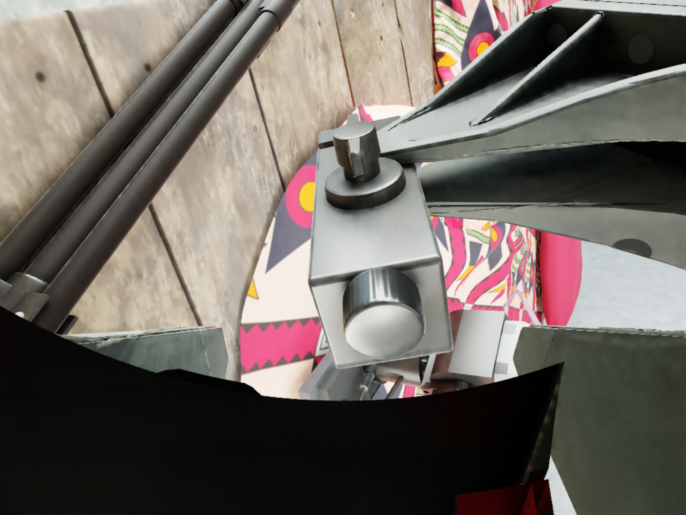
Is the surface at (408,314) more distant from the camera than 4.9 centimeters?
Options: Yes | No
Yes
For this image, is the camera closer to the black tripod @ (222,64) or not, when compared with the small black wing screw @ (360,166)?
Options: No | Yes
No
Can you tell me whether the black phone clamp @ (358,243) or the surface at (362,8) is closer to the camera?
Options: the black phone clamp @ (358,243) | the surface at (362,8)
the black phone clamp @ (358,243)
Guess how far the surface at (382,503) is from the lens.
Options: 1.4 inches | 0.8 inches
0.8 inches
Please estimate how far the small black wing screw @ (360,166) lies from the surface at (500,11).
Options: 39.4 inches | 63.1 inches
39.4 inches
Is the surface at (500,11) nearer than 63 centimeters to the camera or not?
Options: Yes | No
No
